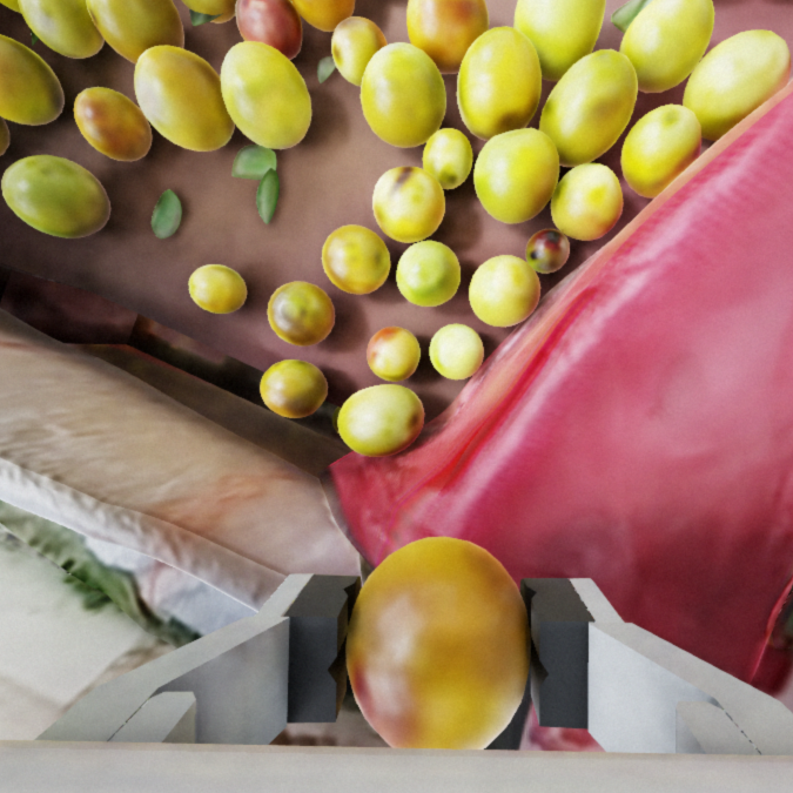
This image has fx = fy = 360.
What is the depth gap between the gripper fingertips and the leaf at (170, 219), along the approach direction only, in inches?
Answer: About 5.1in.
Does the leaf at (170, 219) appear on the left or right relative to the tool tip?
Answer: Left.
